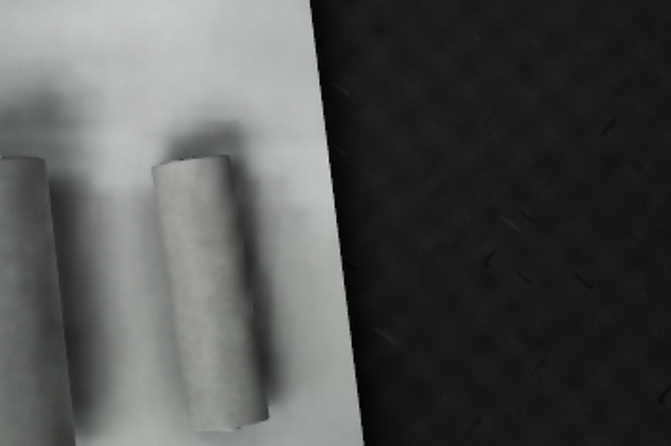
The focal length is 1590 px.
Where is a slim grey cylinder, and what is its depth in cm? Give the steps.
Position in the image: (193, 186)
Endpoints: (189, 158), (230, 430)
Apparent span = √((230 - 189)² + (430 - 158)²) = 275 px
True span ≈ 5.0 cm
Depth = focal length · true span / apparent span = 1590 · 5.0 / 275 = 28.9 cm
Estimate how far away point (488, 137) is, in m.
0.32
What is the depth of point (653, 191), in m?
0.32
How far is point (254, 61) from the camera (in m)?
0.31
